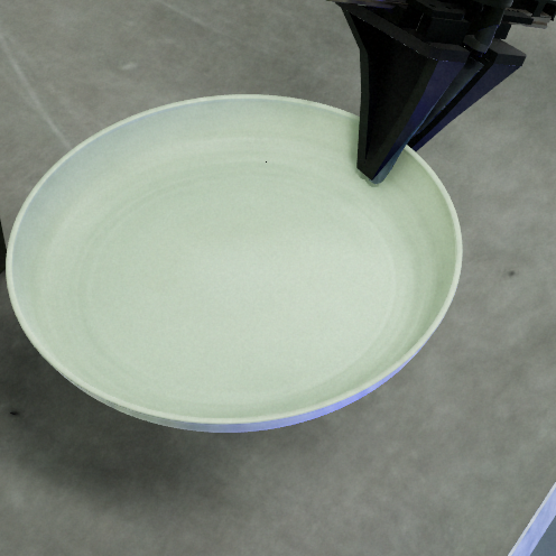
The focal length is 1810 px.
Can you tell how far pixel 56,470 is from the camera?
The depth is 0.868 metres.
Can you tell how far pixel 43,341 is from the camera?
The depth is 0.758 metres.
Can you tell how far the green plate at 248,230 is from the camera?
The depth is 0.815 metres.
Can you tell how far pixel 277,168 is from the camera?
The depth is 0.842 metres.
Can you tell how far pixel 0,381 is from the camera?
The depth is 0.911 metres.
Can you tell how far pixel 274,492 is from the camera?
The depth is 0.852 metres.
